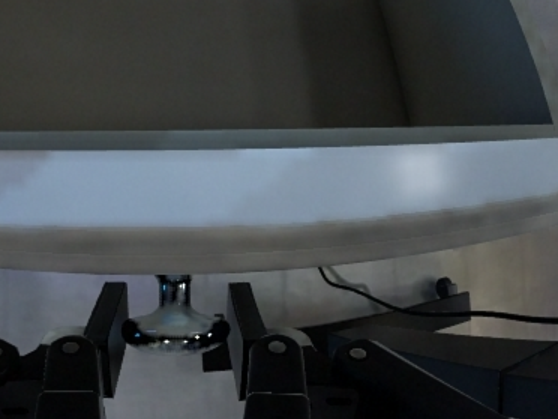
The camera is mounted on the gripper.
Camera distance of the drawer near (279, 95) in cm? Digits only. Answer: 20
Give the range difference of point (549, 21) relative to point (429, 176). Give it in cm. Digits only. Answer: 35
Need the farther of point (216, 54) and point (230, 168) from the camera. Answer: point (216, 54)
